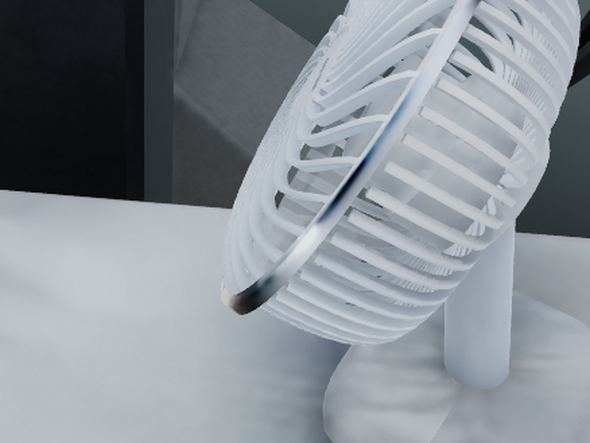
Say the depth of point 256,55. Answer in a sentence.
The distance from the camera to point 256,55 is 132.1 cm.
Guess how far point 555,78 is from the lens. Answer in a sentence.
Point 555,78 has a depth from the camera of 50.5 cm.
Along the viewing direction, how far away is the white desk fan at 424,138? Answer in a sentence.
The white desk fan at 424,138 is at a depth of 54.0 cm.
What is the depth value of point 338,76? Answer in a sentence.
The depth at point 338,76 is 51.5 cm.
Quick one: depth of point 509,434? Answer in a sentence.
Point 509,434 lies at roughly 60.1 cm from the camera.
Along the viewing direction, how far away is point 100,127? Answer in a sentence.
In camera coordinates, point 100,127 has a depth of 100.4 cm.
Depth estimate for point 353,85, please. Answer in a sentence.
The distance between the lens and point 353,85 is 49.9 cm.
Let me know whether point 322,135 is farther from the camera than 20 cm.
Yes
